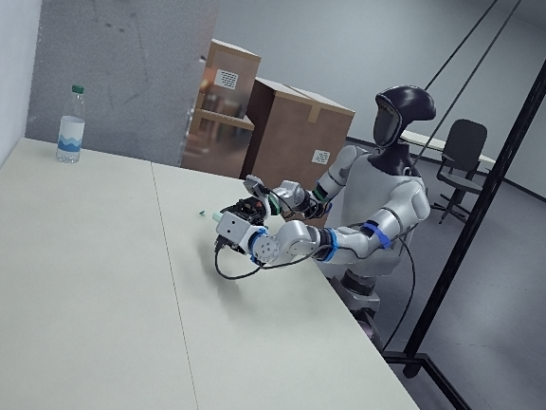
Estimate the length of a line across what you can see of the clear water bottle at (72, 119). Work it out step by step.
Actual size ≈ 20.5 cm
Endpoints: (66, 163), (77, 93)
Apparent size = sqrt((77 - 66)^2 + (163 - 93)^2) = 71 px
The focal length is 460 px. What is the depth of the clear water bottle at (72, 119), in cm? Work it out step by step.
Depth = focal length * actual size / apparent size = 460 * 20.5 / 71 = 132.8 cm
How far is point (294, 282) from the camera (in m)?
1.092
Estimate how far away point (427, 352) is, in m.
2.474
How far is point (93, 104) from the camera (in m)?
1.582
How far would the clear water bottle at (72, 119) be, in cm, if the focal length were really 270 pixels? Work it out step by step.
Depth = focal length * actual size / apparent size = 270 * 20.5 / 71 = 78.0 cm
